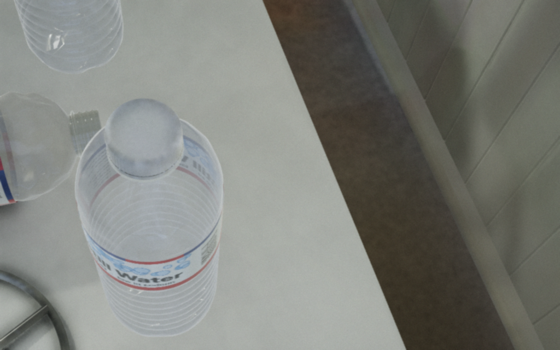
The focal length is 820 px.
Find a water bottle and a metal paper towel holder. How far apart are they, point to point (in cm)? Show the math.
Water bottle: pixel (128, 234), depth ≈ 32.9 cm
Metal paper towel holder: pixel (43, 302), depth ≈ 46.7 cm
Difference in the image plane ≈ 8.8 cm
Depth difference = 46.7 - 32.9 = 13.8 cm
Total distance = √(difference in the image plane² + depth difference²) = √(8.8² + 13.8²) = 16.4 cm
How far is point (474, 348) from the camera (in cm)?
125.6
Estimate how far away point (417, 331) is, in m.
1.260
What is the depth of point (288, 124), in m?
0.539
